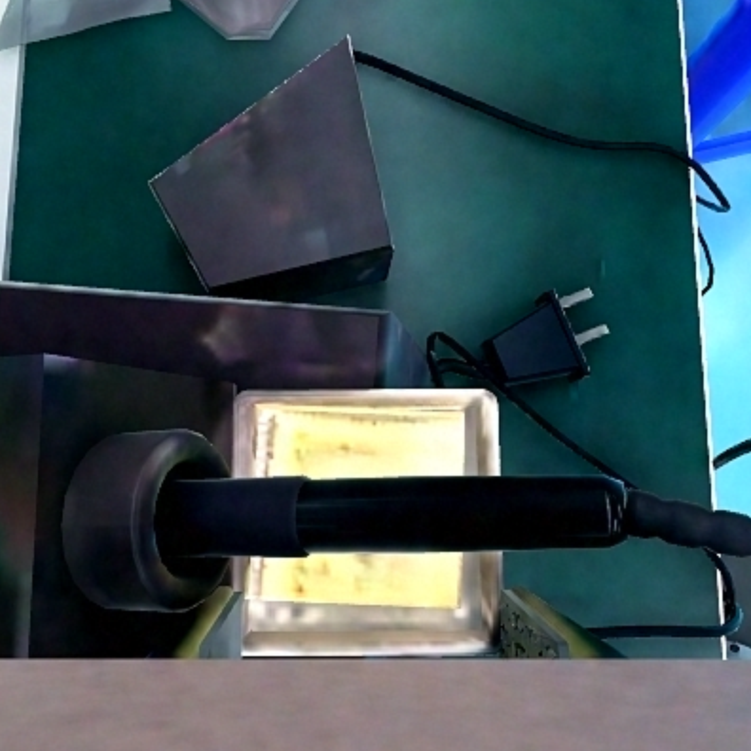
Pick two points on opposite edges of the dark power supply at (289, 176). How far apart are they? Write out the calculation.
Real span ≈ 8.2 cm
Edges: (159, 205), (375, 157)
Span in the image = √((375 - 159)² + (205 - 157)²) = 221 px
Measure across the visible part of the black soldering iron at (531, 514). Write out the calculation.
Real span ≈ 1.3 cm
Edges: (531, 549), (533, 476)
Span in the image = √((533 - 531)² + (549 - 476)²) = 73 px
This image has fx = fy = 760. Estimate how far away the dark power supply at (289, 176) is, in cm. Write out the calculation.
Distance from the camera = focal length · real span / span in the image = 760 · 8.2 / 221 = 28.2 cm
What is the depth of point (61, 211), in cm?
33.3
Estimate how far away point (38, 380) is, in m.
0.153
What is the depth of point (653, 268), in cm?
32.7
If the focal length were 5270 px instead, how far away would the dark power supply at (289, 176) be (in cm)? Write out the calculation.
Distance from the camera = focal length · real span / span in the image = 5270 · 8.2 / 221 = 195.5 cm
